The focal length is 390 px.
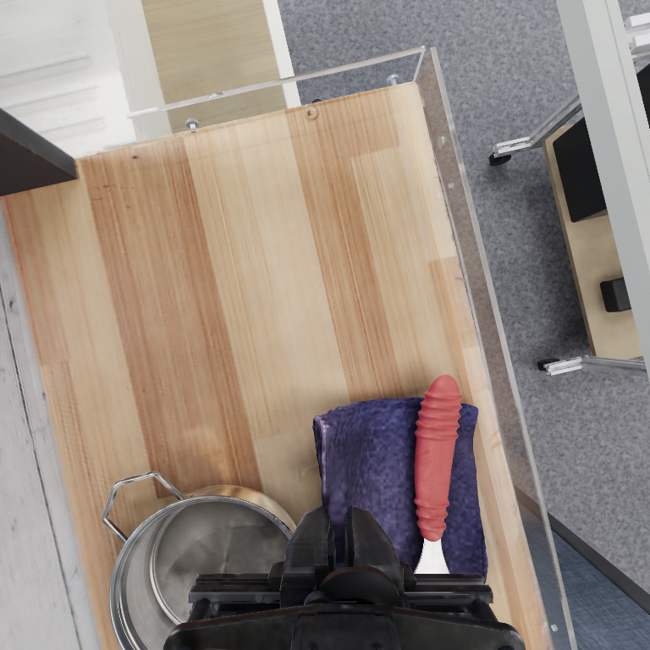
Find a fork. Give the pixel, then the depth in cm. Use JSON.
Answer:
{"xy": [439, 459], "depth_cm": 20.3}

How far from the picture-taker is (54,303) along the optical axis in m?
0.222

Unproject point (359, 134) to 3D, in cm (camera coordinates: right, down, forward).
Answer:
(2.0, -11.0, 22.4)

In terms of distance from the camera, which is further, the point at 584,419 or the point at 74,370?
the point at 584,419

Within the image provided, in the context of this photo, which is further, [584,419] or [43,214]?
[584,419]

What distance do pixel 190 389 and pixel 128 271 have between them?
7.7 cm

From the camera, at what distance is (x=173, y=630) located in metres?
0.112

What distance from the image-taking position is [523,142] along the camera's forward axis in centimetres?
75.9

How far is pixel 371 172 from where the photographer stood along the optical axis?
0.224 m

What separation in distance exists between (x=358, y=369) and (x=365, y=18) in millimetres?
915

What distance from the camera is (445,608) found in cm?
13.1

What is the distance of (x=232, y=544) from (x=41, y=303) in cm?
17.5

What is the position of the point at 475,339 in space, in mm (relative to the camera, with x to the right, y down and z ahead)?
(86, 9, 223)

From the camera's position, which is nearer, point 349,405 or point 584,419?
point 349,405

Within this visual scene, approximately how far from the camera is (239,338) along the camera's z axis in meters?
0.223

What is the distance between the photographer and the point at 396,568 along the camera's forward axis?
0.416 feet

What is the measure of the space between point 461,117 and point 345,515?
0.891 metres

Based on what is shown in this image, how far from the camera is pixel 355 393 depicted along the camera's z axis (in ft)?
0.731
